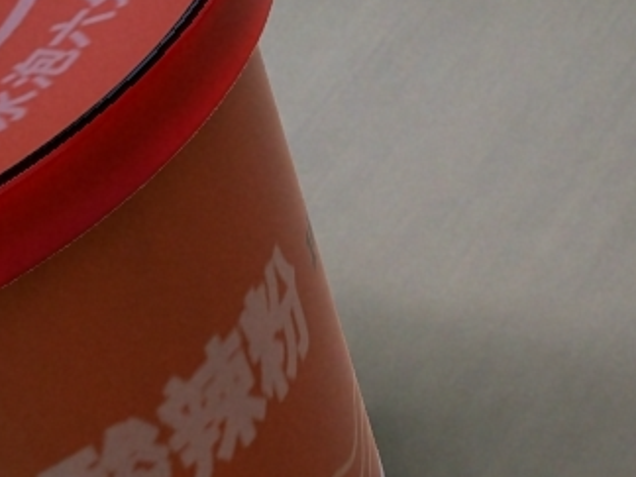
the surface at column 20, row 8 depth from viewpoint: 220 millimetres
more remote of the surface at column 332, row 87 and the surface at column 293, row 248: the surface at column 332, row 87
est. distance the surface at column 20, row 8 to the surface at column 513, row 79: 172 millimetres
depth at the surface at column 513, row 79: 376 millimetres
the surface at column 332, row 87 / the surface at column 105, row 432 distance: 186 millimetres
distance from the surface at column 474, row 281 to the surface at column 342, row 101: 70 millimetres
